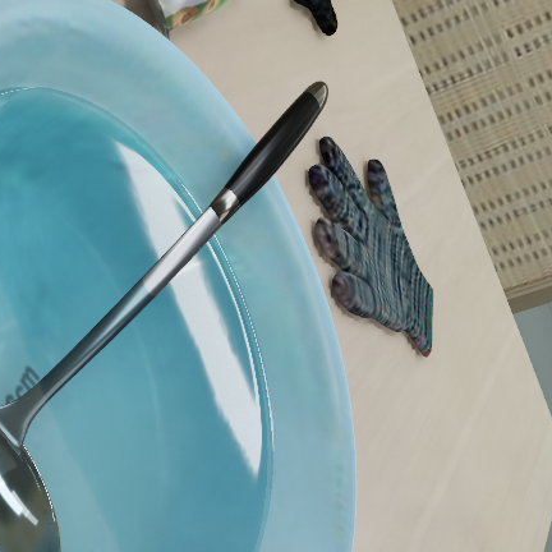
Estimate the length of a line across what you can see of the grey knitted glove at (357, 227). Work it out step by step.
Physical size ≈ 14.7 cm
Edges: (322, 138), (399, 331)
Apparent size = √((399 − 322)² + (331 − 138)²) = 208 px
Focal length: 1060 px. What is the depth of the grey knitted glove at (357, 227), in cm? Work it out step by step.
Distance from the camera = focal length × physical size / apparent size = 1060 × 14.7 / 208 = 74.9 cm
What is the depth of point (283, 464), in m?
0.450
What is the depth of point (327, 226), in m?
0.690
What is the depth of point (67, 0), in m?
0.365
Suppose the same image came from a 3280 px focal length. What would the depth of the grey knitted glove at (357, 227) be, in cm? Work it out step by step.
Distance from the camera = focal length × physical size / apparent size = 3280 × 14.7 / 208 = 231.8 cm
